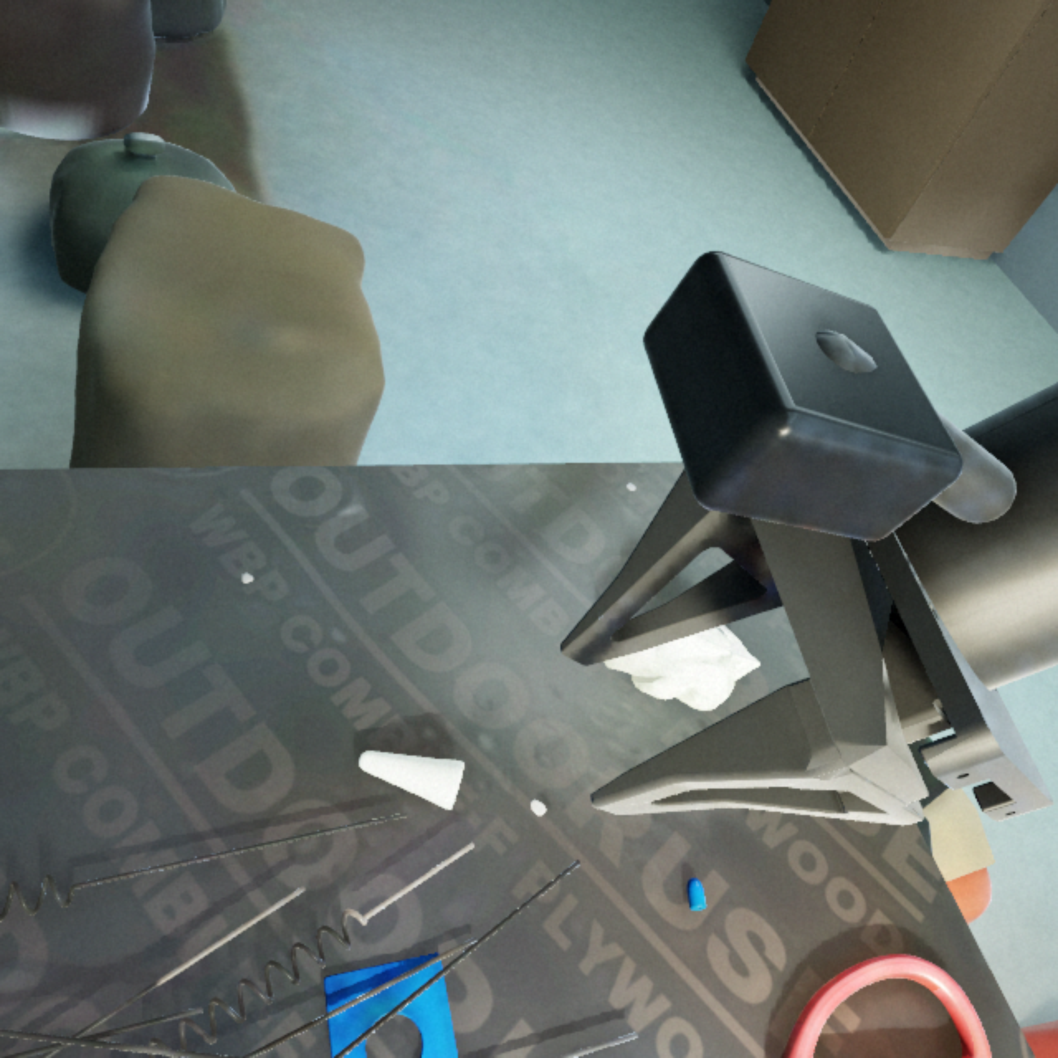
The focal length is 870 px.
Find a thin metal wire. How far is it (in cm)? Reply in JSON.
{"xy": [202, 1034], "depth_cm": 22.3}
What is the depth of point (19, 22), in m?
1.55
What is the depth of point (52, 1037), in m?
0.21
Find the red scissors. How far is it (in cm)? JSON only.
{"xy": [971, 1030], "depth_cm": 28.1}
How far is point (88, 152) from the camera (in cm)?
147.1
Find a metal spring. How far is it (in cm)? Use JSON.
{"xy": [85, 883], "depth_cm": 24.0}
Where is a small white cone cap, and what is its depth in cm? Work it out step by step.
Position in the image: (415, 779)
Endpoints: (362, 754), (459, 786)
Apparent size = sqrt((459 - 362)^2 + (786 - 754)^2) = 102 px
Physical size ≈ 3.4 cm
Distance = focal length * physical size / apparent size = 870 * 3.4 / 102 = 29.0 cm
